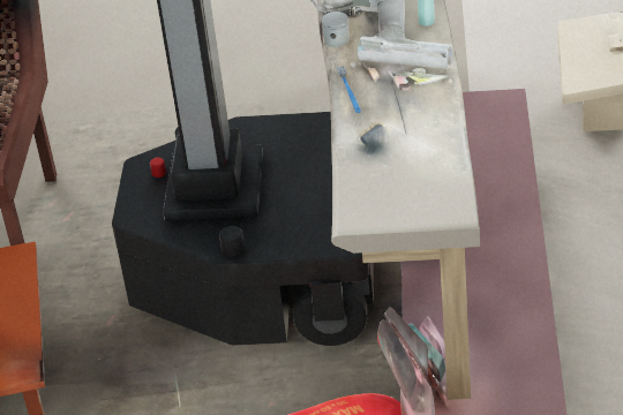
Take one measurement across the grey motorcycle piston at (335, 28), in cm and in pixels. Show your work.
Real size ≈ 7.9 cm
Edge pixels: (334, 11), (337, 46)
Apparent size = √((337 − 334)² + (46 − 11)²) = 35 px
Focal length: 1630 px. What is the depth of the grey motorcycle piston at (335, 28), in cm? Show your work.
Distance = focal length × real size / apparent size = 1630 × 7.9 / 35 = 367.9 cm
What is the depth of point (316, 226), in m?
3.74
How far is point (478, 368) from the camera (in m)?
3.48
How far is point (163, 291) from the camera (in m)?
3.84
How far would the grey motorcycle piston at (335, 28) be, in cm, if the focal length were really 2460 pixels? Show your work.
Distance = focal length × real size / apparent size = 2460 × 7.9 / 35 = 555.3 cm
